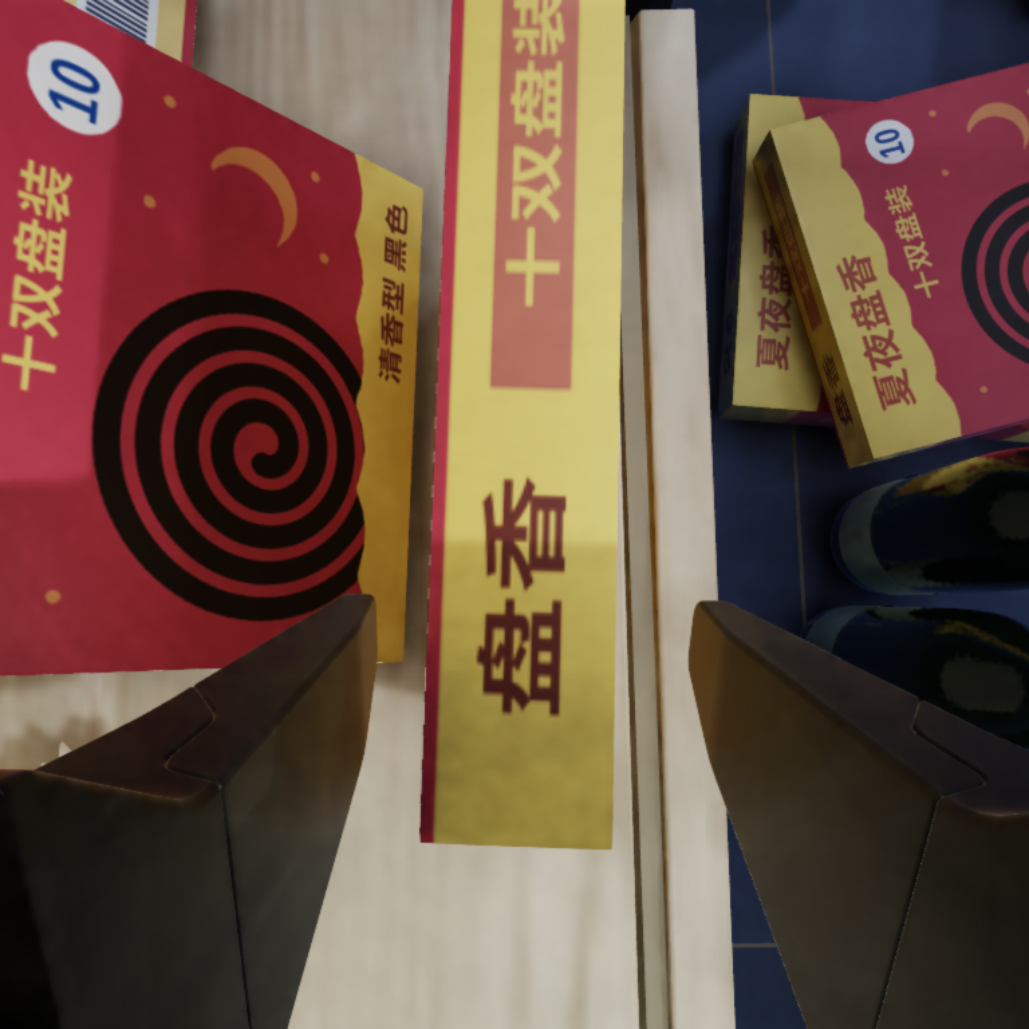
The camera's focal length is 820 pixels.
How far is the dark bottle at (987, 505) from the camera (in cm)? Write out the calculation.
Real size ≈ 4.1 cm
Edge pixels: (979, 456), (1001, 590)
Size in pixels = sqrt((1001 - 979)^2 + (590 - 456)^2) = 136 px
Distance from the camera = focal length * real size / size in pixels = 820 * 4.1 / 136 = 24.7 cm
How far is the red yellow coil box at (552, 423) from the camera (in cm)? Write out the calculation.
Real size ≈ 2.3 cm
Edge pixels: (435, 422), (618, 425)
Size in pixels = sqrt((618 - 435)^2 + (425 - 422)^2) = 183 px
Distance from the camera = focal length * real size / size in pixels = 820 * 2.3 / 183 = 10.3 cm
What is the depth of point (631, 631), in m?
0.235
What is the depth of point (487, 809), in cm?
9.7
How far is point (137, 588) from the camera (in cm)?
16.6
